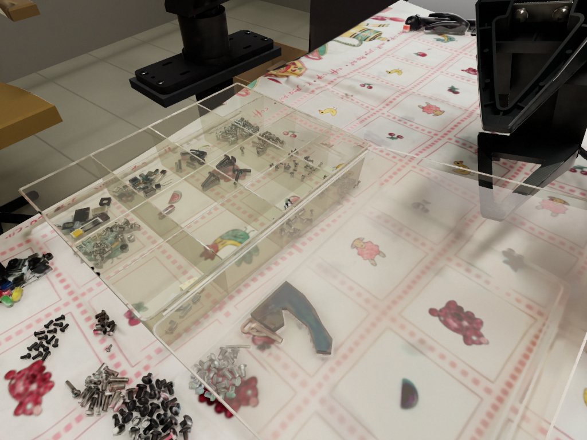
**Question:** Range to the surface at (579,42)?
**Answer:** Its depth is about 19.5 centimetres.

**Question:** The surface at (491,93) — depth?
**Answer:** Depth: 20.8 centimetres.

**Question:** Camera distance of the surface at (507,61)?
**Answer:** I'd estimate 24.4 centimetres.

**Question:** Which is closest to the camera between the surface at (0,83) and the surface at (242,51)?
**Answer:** The surface at (242,51) is closer to the camera.

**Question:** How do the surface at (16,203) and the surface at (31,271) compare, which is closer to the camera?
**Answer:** It's the surface at (31,271).

